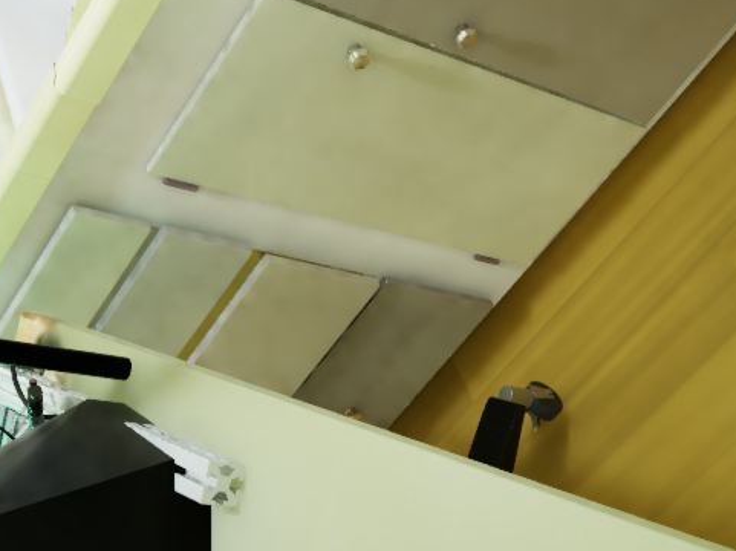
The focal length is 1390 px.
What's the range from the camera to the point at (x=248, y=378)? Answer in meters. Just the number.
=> 2.05
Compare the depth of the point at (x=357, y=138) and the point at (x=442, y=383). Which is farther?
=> point at (x=442, y=383)
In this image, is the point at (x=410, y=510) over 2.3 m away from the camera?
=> no
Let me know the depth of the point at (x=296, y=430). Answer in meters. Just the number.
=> 1.17
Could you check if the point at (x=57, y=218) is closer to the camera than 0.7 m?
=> no
